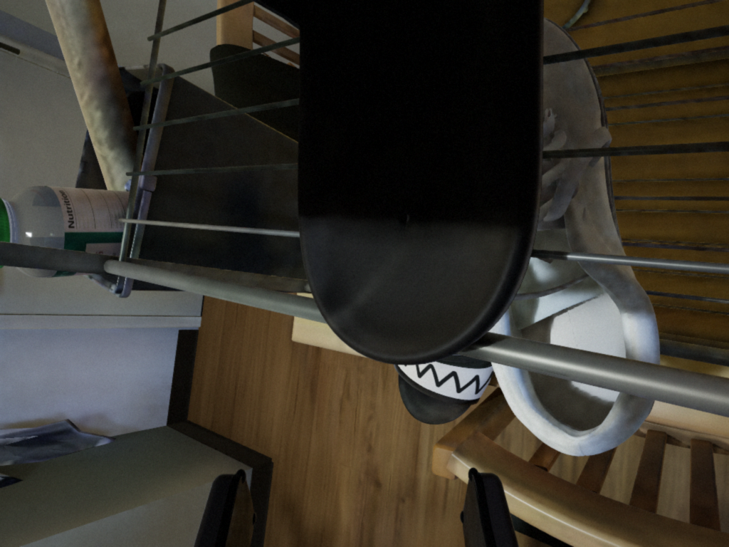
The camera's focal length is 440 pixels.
Of the surface at <93, 335> and the surface at <290, 305>, the one in front from the camera's view is the surface at <290, 305>.
Relative to the camera, the shoe rack at pixel <285, 303> sits at a depth of 19.8 cm.
The surface at <294, 295> lies at roughly 19.9 cm from the camera.
The depth of the surface at <676, 410> is 44.9 cm.
From the viewpoint of this photo, the surface at <361, 362> is 158.4 cm away.
Between the shoe rack at pixel <285, 303> and the surface at <294, 295>, the distance is 0.5 cm.
From the lens, the surface at <368, 210> is about 15.6 cm away.
